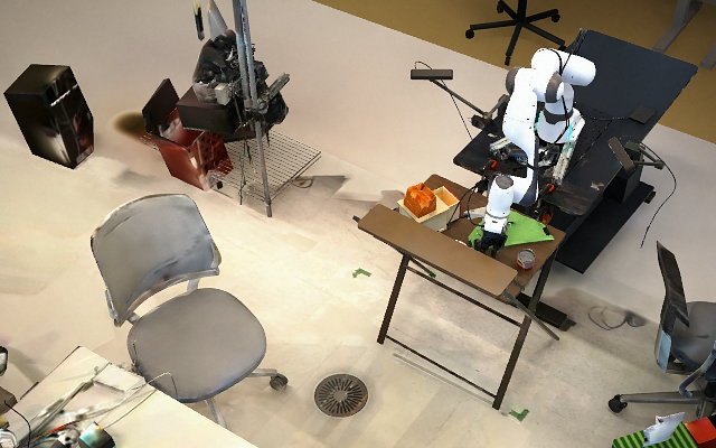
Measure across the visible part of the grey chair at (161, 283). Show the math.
Real span ≈ 80.1 cm
Endpoints: (119, 206), (221, 392)
Span in the image = √((221 - 119)² + (392 - 206)²) = 212 px
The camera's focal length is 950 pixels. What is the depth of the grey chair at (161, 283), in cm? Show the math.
Distance from the camera = focal length · real span / span in the image = 950 · 80.1 / 212 = 358.9 cm
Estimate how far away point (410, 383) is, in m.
4.117
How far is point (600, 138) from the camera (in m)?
4.068
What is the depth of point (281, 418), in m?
4.004
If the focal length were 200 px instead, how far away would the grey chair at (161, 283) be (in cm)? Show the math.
Distance from the camera = focal length · real span / span in the image = 200 · 80.1 / 212 = 75.6 cm
